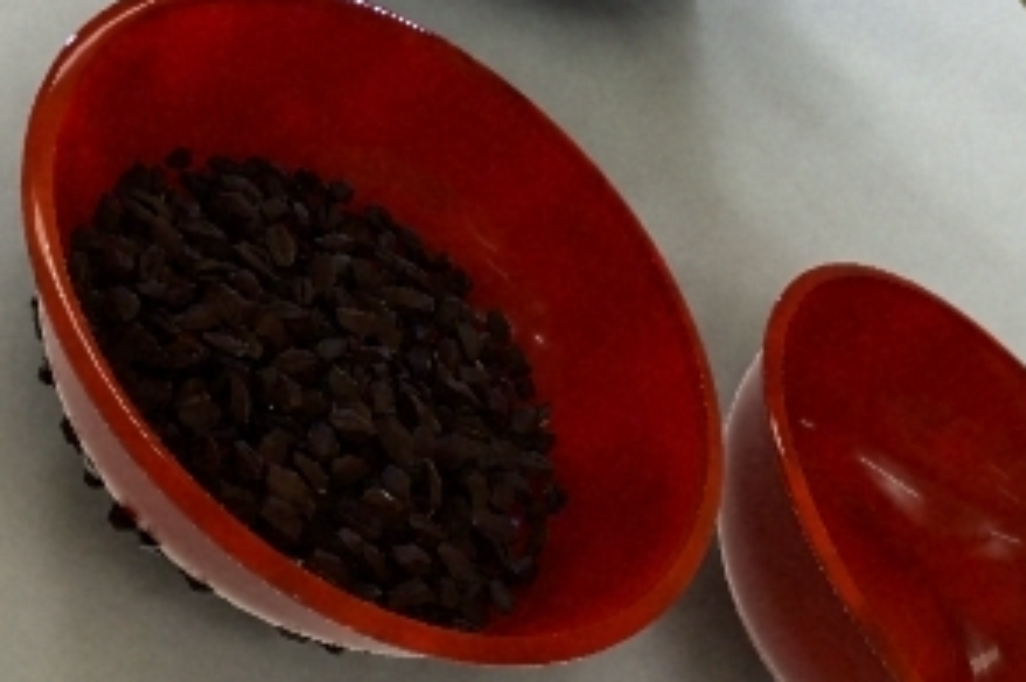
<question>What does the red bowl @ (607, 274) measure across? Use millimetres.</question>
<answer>It's about 154 millimetres across.</answer>
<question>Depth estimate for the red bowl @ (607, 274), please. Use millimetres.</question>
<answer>The depth is 335 millimetres.</answer>
